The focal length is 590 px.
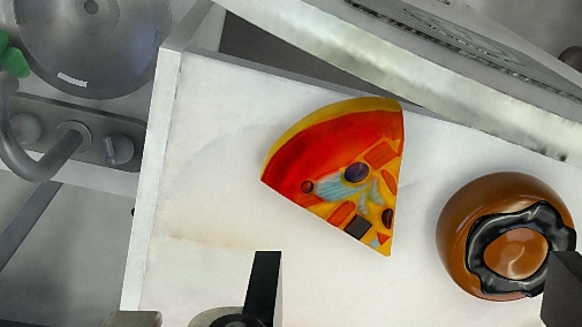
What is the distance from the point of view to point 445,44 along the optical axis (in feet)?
0.78

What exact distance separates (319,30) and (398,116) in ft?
0.18

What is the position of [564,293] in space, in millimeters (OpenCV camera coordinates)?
(70, 33, 145)

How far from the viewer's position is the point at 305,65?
19.39 inches

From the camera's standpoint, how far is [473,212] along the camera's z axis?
9.68 inches

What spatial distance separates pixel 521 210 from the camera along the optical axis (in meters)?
0.24

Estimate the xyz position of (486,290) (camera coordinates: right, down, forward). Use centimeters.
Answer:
(8.8, 5.7, 25.8)

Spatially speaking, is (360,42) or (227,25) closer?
(360,42)

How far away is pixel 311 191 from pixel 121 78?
43.8 centimetres

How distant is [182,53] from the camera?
24.2cm

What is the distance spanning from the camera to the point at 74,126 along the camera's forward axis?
628 mm

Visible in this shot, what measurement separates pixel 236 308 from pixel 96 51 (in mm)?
563

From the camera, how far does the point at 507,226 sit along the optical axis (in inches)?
9.60

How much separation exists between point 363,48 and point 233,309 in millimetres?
103

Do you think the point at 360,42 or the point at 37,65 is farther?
the point at 37,65

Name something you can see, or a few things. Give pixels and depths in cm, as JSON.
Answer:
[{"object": "long white panel", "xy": [358, 15], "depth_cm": 22.3}, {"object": "brown toy donut", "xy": [503, 219], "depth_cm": 24.2}]

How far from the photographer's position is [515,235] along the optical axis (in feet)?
0.82
